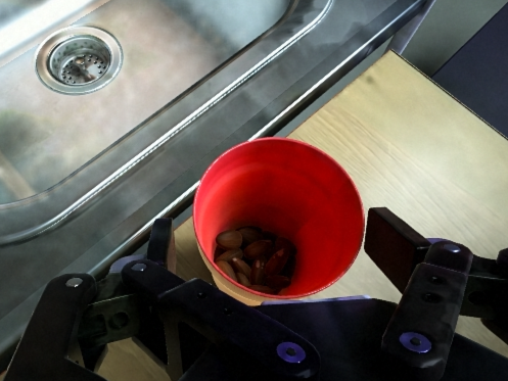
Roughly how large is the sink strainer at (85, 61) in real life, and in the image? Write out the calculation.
Real size ≈ 8.2 cm
Opposite edges: (49, 61), (110, 61)
Size in pixels = 110 − 49 = 61 px
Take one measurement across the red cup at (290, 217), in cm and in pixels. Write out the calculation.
Real size ≈ 7.7 cm
Opposite edges: (194, 230), (362, 208)
Size in pixels = √((362 − 194)² + (230 − 208)²) = 169 px
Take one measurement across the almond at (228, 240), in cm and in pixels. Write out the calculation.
Real size ≈ 1.8 cm
Opposite edges: (215, 240), (242, 240)
Size in pixels = 242 − 215 = 27 px
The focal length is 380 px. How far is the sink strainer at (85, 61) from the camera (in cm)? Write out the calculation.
Depth = focal length × real size ÷ size in pixels = 380 × 8.2 ÷ 61 = 51.1 cm
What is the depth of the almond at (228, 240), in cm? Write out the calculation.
Depth = focal length × real size ÷ size in pixels = 380 × 1.8 ÷ 27 = 25.3 cm
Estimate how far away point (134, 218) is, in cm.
27.6
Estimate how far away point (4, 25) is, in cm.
50.0
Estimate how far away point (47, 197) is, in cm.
27.7
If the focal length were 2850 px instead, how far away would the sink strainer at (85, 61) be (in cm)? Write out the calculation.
Depth = focal length × real size ÷ size in pixels = 2850 × 8.2 ÷ 61 = 383.1 cm
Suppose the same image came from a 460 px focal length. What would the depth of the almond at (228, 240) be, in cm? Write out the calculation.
Depth = focal length × real size ÷ size in pixels = 460 × 1.8 ÷ 27 = 30.7 cm
